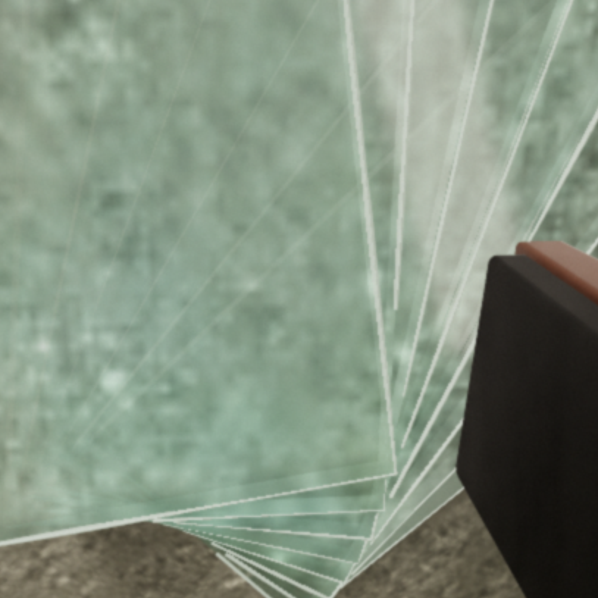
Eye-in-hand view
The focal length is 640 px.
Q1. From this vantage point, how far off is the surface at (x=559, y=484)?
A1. 0.052 m.

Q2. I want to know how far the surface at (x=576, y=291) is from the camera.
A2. 0.055 m.

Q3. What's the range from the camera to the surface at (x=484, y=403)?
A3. 0.065 m.

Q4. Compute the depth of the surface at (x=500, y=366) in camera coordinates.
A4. 0.061 m.

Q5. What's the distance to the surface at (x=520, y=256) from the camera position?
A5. 0.063 m.

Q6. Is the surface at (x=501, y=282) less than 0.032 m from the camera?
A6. No.

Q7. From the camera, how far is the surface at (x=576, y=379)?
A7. 0.049 m.

